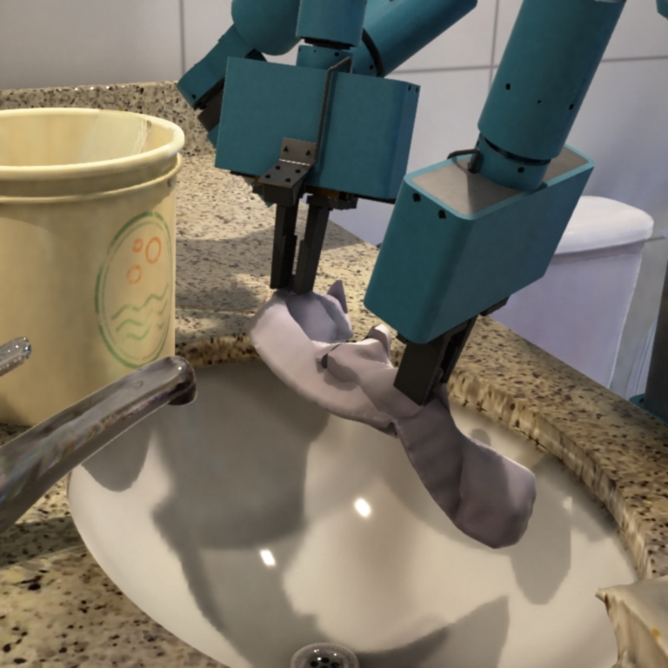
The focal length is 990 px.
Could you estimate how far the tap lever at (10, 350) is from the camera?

It's about 52.3cm away.

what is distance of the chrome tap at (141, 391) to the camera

55.7cm.

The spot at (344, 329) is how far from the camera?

Estimated at 78.0cm.

